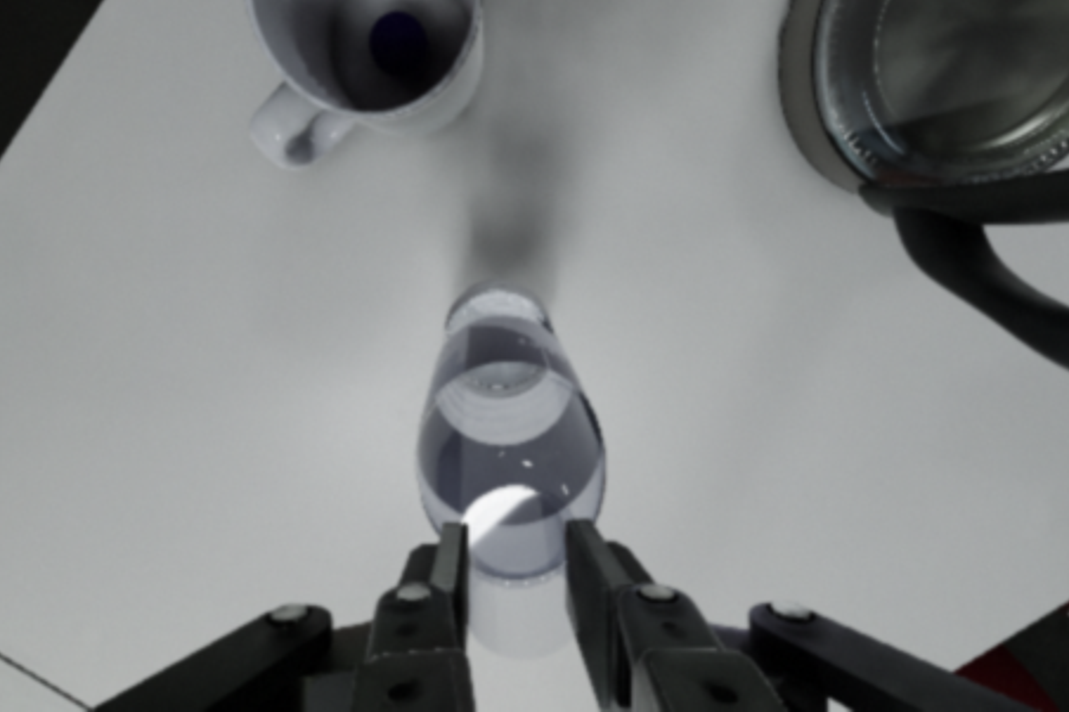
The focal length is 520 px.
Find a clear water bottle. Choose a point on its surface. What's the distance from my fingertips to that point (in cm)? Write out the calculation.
Where the fingertips would meet: pixel (518, 565), depth ≈ 12.8 cm
Clear water bottle: pixel (476, 426), depth ≈ 14.2 cm
Forward = object depth - fingertip depth = 14.2 - 12.8 = 1.4 cm
Right of the fingertips ≈ -1.1 cm
Down from the fingertips ≈ -3.1 cm
Straight-line distance = √(forward² + right² + down²) = √(1.4² + (-1.1)² + (-3.1)²) = 3.6 cm
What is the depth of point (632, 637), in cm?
7.2
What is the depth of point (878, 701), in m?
0.06
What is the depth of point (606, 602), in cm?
9.1
